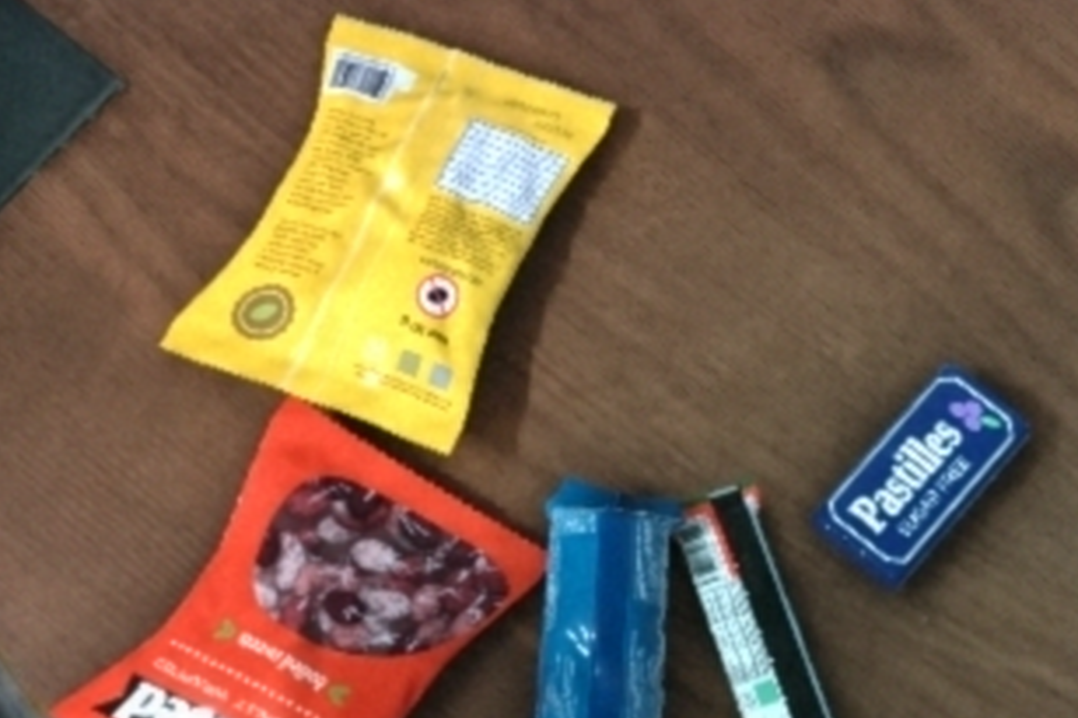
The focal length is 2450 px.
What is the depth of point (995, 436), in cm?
89.9
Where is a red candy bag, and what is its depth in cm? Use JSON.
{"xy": [313, 614], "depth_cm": 87.0}
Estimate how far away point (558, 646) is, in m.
0.86
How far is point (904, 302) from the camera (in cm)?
93.5
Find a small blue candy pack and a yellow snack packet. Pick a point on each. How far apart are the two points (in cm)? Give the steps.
Small blue candy pack: at (901, 467), depth ≈ 89.5 cm
Yellow snack packet: at (334, 285), depth ≈ 90.3 cm
Gap in the image plane ≈ 22.0 cm
Depth gap = 90.3 - 89.5 = 0.8 cm
Total distance = √(gap in the image plane² + depth gap²) = √(22.0² + 0.8²) = 22.0 cm
